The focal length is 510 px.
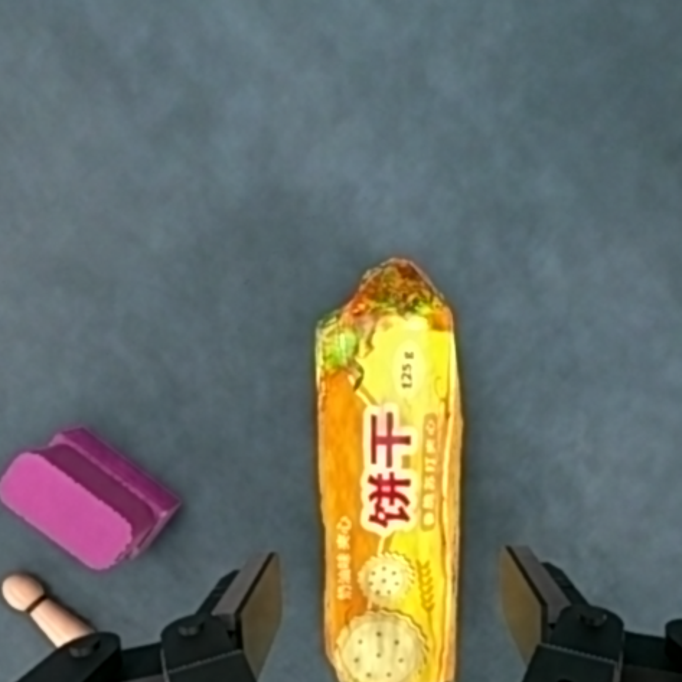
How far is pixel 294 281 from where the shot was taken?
25.2 cm

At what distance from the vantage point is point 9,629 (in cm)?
26.2

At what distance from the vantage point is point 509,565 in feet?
0.409

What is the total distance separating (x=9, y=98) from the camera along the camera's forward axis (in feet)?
0.876

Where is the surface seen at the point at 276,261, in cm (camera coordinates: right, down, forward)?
(-2.8, -3.3, 25.3)

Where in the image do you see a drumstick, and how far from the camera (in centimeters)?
[22, 596], 24.7 centimeters

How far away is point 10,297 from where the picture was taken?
26.5 cm

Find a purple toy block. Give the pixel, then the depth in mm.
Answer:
(77, 476), 222 mm

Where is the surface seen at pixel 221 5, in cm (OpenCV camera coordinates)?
(-5.0, -14.5, 25.8)

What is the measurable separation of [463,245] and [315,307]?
7.6cm

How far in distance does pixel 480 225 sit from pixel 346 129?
3.00 inches

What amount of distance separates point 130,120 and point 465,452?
222mm

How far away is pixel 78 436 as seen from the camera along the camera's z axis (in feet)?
0.816

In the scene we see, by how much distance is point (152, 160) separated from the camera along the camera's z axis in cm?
26.0

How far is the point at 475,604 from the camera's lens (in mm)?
238

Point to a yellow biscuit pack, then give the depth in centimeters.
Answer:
(381, 459), 18.8 centimeters
